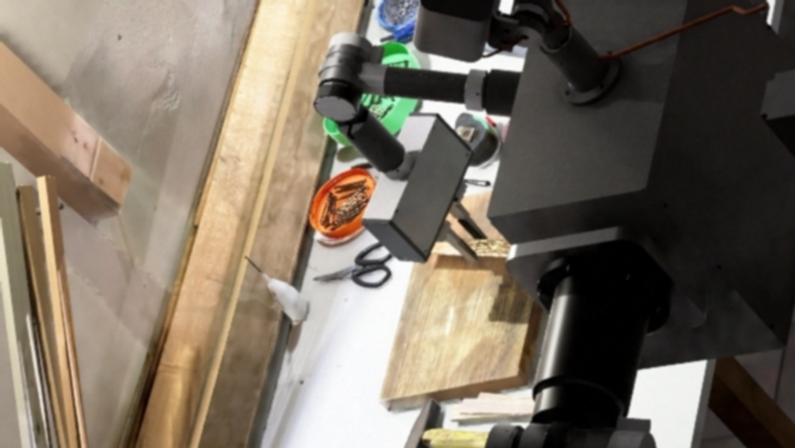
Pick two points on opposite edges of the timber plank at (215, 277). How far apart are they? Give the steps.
True size ≈ 7.2 cm
Edge pixels: (186, 269), (241, 285)
Size in pixels = √((241 − 186)² + (285 − 269)²) = 57 px
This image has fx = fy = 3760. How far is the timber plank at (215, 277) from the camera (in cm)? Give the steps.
Distance = focal length × true size / size in pixels = 3760 × 7.2 / 57 = 474.9 cm
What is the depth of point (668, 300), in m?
3.579
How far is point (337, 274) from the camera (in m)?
4.622
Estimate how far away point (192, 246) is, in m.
4.681
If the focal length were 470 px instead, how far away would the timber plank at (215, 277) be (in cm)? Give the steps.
Distance = focal length × true size / size in pixels = 470 × 7.2 / 57 = 59.4 cm
